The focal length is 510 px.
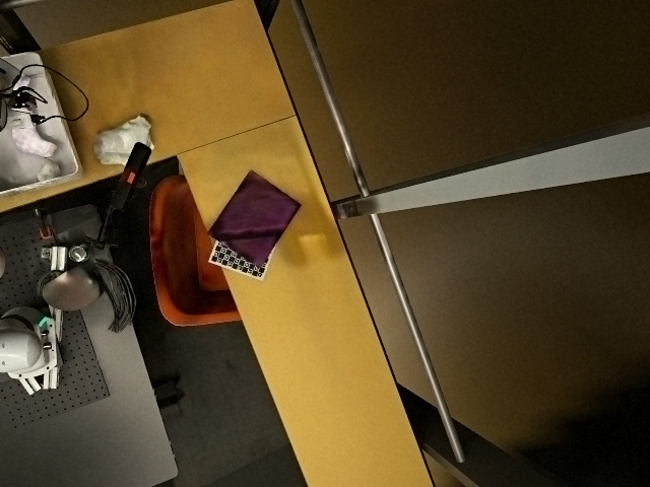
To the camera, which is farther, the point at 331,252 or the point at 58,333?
the point at 331,252

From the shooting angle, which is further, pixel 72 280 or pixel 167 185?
pixel 167 185

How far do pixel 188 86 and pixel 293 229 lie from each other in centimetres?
63.4

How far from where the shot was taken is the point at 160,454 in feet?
5.86

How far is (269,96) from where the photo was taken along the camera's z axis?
189.5 cm

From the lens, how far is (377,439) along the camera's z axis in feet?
6.60

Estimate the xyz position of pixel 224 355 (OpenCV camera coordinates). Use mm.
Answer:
(-508, 570, 2589)

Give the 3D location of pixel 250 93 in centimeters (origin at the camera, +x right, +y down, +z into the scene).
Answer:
(-27.4, -55.1, 187.6)

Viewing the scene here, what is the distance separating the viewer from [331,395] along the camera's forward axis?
196.1 cm

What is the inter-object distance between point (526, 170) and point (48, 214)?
148.2 cm

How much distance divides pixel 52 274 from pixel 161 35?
2.947 feet

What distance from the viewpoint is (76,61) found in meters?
1.72

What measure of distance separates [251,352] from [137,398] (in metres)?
0.90

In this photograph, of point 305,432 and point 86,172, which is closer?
point 86,172

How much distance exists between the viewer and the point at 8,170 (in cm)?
165.7

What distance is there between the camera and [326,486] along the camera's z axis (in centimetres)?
195.5

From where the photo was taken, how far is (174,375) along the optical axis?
2522mm

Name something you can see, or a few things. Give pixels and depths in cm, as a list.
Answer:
- chequered sheet (222, 257): 184.7 cm
- purple cloth (245, 212): 186.4 cm
- smooth grey ovoid (68, 286): 160.8 cm
